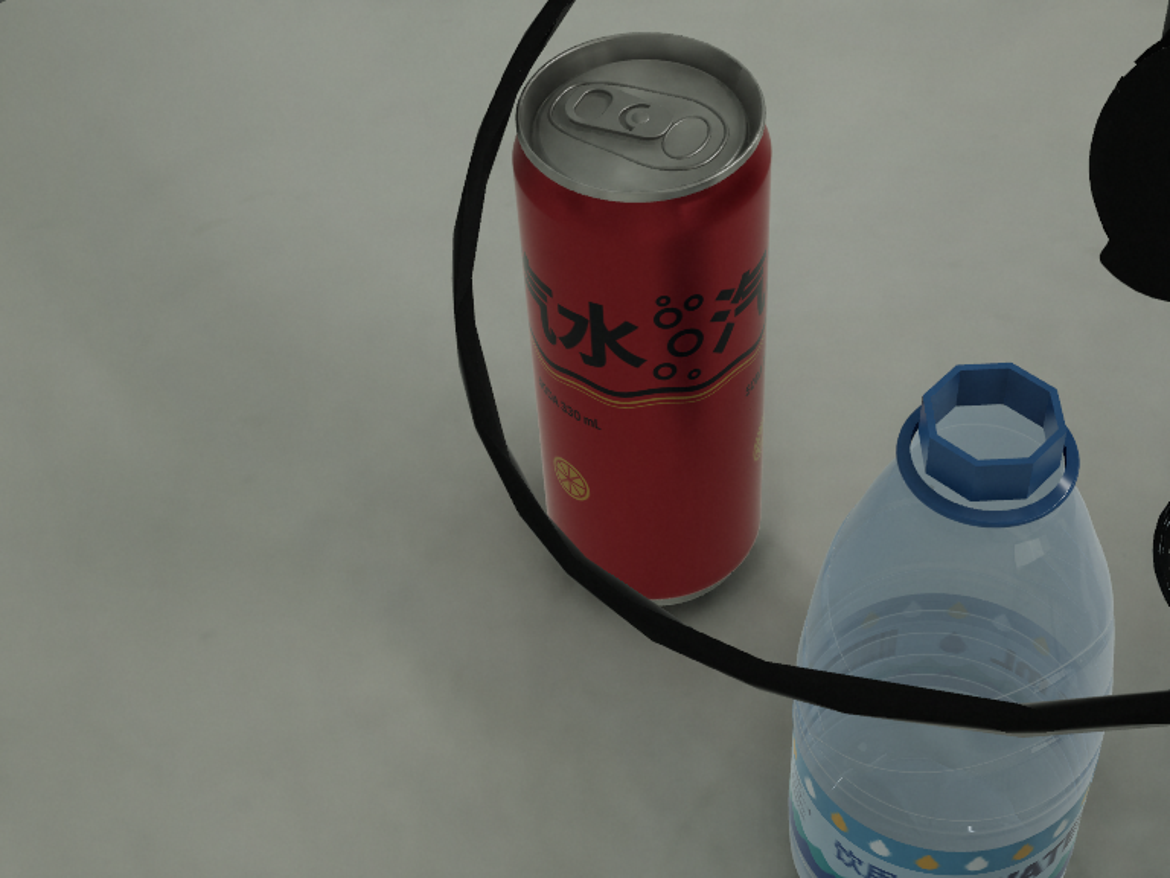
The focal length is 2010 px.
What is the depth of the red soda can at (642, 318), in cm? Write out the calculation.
Physical size ≈ 5.6 cm
Endpoints: (527, 318), (767, 318)
Size in pixels = 767 − 527 = 240 px
Depth = focal length × physical size ÷ size in pixels = 2010 × 5.6 ÷ 240 = 46.9 cm
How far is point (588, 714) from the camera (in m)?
0.507
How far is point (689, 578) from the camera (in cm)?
51.4
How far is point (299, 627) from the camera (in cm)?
52.9
